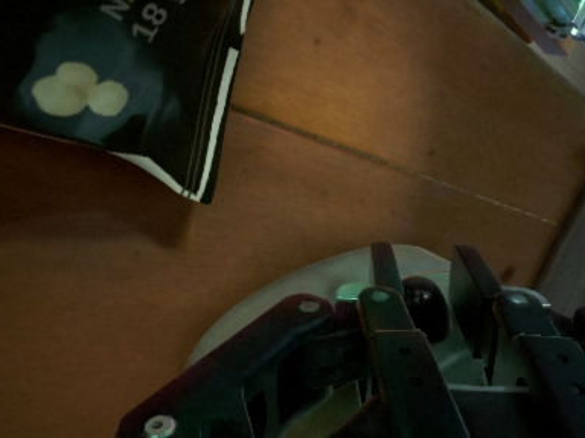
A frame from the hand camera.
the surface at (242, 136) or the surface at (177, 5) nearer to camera the surface at (177, 5)
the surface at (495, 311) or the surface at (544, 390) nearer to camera the surface at (544, 390)
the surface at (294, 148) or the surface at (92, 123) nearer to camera the surface at (92, 123)
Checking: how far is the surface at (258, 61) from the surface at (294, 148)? 0.037 m
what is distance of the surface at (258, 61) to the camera 0.170 m
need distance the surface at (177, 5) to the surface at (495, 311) 0.109 m
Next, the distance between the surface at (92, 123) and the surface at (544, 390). 0.118 m
